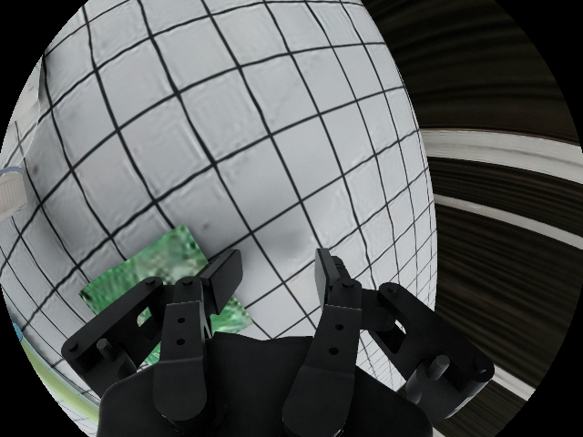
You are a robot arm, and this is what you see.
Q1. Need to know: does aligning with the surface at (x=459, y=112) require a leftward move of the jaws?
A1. nope

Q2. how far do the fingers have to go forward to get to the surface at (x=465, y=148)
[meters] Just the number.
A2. 0.177

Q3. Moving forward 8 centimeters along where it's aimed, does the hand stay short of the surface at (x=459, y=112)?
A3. yep

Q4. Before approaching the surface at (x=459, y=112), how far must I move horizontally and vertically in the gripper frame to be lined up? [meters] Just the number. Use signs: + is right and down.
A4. 0.307, -0.175

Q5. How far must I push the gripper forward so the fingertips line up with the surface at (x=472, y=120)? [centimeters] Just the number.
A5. 15.4

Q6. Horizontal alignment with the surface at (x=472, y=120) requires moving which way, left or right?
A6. right

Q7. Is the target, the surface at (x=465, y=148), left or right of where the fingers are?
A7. right

